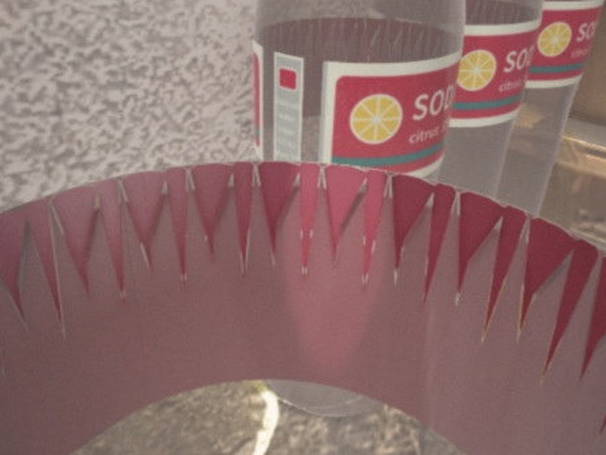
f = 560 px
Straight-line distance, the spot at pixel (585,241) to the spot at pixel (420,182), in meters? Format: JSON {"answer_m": 0.025}
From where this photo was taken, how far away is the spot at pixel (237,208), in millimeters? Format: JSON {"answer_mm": 93}
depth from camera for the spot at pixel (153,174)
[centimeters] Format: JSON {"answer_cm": 8.6}
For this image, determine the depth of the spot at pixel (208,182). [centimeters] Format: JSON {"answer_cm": 9.0}
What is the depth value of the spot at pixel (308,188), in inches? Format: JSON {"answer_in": 3.6}
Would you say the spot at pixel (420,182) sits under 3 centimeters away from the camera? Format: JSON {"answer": false}
